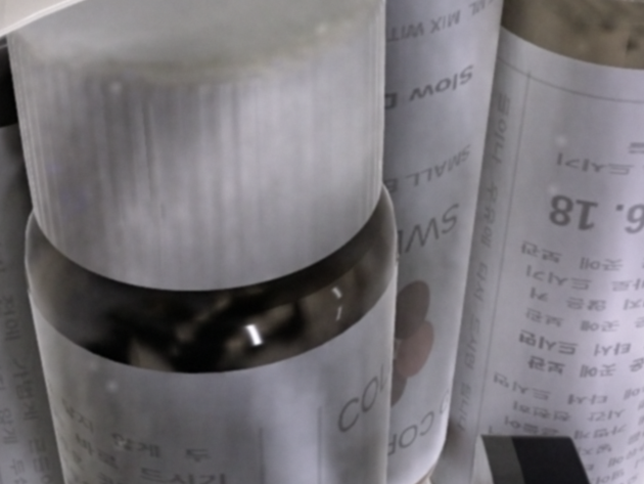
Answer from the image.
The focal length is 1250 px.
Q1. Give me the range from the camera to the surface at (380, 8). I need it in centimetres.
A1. about 6.8 cm

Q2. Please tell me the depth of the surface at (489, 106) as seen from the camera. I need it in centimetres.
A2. about 9.7 cm

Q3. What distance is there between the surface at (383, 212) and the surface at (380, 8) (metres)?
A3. about 0.014 m

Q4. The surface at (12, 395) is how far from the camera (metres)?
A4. about 0.094 m

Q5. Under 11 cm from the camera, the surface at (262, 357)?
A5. yes

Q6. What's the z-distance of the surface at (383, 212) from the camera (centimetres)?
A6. about 7.7 cm

